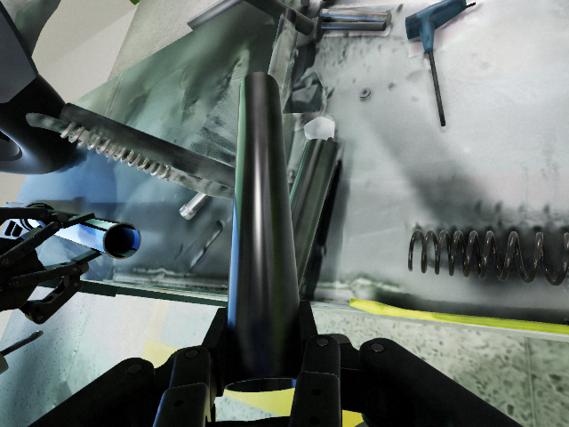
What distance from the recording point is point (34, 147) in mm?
617

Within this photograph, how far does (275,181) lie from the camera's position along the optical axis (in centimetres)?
18.3

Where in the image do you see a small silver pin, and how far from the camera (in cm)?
(193,205), 42.3 cm

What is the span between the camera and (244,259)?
150mm

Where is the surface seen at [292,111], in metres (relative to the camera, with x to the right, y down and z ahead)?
(0.011, -0.127, 0.378)

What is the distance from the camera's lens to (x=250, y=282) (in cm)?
14.1

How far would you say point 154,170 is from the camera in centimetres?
26.6

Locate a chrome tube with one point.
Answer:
(128, 237)

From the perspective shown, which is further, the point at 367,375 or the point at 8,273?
the point at 8,273

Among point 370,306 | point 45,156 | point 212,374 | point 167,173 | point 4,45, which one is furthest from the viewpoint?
point 45,156

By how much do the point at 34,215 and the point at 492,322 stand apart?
0.437 meters

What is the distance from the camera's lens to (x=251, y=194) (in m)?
0.174

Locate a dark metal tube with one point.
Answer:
[268, 344]

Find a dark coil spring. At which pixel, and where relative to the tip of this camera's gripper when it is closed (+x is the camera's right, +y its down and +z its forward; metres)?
[539, 244], offset (0.167, -0.036, 0.032)

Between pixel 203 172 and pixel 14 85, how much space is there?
13.5 centimetres

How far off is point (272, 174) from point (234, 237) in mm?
46

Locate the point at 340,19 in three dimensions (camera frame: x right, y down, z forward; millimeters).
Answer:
(74, -257, 402)

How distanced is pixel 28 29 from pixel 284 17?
29.6cm

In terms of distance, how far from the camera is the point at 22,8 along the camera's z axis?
15.9 cm

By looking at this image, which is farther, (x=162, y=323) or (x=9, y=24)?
(x=162, y=323)

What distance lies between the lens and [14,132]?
0.565 m
